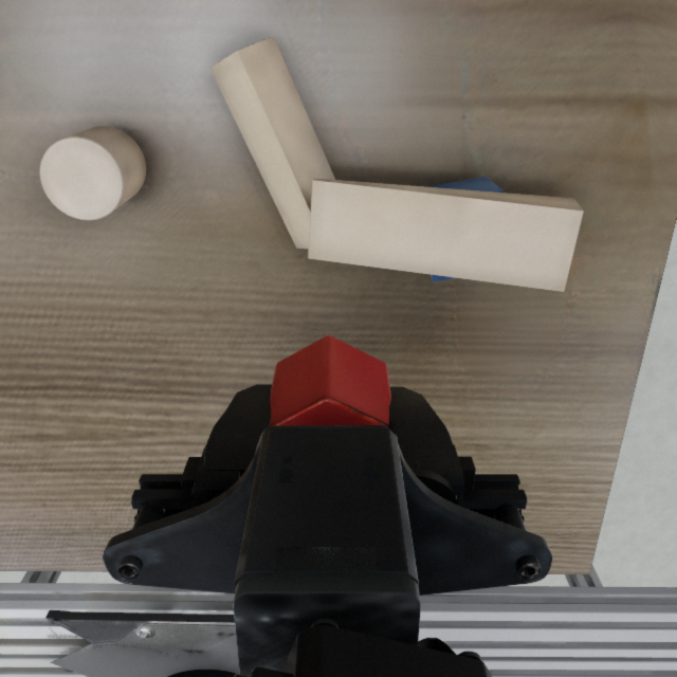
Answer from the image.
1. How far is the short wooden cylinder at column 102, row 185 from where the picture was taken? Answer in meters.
0.222 m
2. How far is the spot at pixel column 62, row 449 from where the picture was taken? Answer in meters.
0.305 m
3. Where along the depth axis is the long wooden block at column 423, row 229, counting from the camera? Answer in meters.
0.221 m
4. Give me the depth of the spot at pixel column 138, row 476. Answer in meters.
0.313 m
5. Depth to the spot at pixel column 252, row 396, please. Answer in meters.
0.193 m
